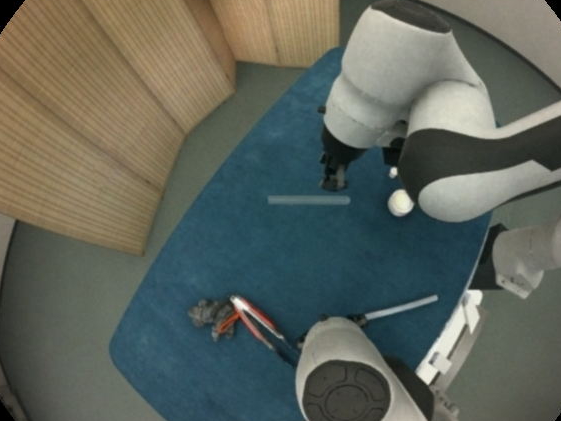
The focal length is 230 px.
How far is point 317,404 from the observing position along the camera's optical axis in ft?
0.43

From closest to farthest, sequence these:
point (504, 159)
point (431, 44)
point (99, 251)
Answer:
point (504, 159), point (431, 44), point (99, 251)

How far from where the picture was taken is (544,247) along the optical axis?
0.26 m

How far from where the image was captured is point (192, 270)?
571mm

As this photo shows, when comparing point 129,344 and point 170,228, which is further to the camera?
point 170,228

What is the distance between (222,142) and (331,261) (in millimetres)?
1345

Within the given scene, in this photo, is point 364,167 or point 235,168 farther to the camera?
point 235,168

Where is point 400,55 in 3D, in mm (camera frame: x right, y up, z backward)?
(95, 125, -140)

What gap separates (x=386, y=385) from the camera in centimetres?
12.6

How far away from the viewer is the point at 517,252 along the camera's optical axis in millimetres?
347

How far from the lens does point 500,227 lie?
454 millimetres

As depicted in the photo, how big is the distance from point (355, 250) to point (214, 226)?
36.1 cm

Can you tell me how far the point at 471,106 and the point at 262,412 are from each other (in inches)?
27.31

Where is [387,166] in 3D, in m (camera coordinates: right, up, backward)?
(0.282, 0.118, -0.565)

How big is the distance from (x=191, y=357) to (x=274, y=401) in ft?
0.80

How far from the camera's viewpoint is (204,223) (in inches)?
23.81

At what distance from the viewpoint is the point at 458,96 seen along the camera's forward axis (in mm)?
141
